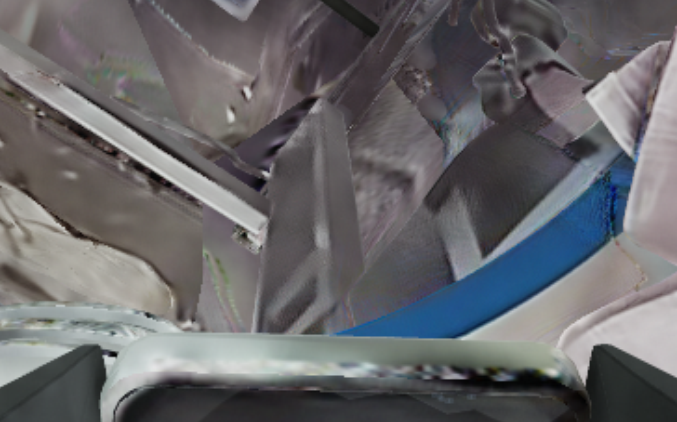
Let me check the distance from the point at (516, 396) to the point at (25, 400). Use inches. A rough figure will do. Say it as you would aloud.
Three inches.
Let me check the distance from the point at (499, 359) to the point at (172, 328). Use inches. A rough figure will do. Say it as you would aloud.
Six inches.
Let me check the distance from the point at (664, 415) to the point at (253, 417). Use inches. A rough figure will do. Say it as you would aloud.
Two inches.
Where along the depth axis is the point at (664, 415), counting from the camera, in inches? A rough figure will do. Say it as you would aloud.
Four inches.
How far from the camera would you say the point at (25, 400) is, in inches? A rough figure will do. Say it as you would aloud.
Four inches.
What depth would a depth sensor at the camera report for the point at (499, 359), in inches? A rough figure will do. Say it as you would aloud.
Five inches.
